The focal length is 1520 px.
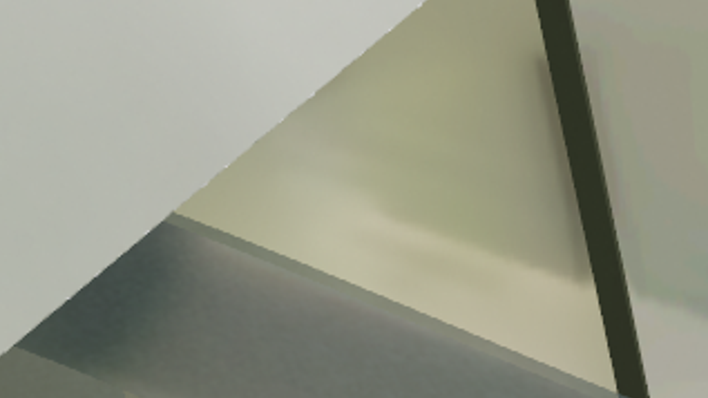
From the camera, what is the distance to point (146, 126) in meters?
0.390

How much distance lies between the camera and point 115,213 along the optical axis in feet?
1.235

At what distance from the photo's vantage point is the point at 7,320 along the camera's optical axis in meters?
0.340

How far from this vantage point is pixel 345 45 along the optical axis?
48.2cm

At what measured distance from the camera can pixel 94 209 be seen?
0.370 metres

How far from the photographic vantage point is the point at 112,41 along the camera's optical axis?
38.0 cm

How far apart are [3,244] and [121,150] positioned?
0.165 feet

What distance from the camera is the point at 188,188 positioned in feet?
1.326

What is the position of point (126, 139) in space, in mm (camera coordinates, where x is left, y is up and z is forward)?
(58, 15, 382)

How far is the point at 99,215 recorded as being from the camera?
371 mm

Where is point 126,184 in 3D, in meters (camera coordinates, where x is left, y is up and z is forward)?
(0.058, 0.004, 0.381)

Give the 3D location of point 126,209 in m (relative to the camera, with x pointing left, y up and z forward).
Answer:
(0.057, -0.003, 0.380)

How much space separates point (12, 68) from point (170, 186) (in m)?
0.065

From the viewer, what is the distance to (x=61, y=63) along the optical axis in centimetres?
36.2
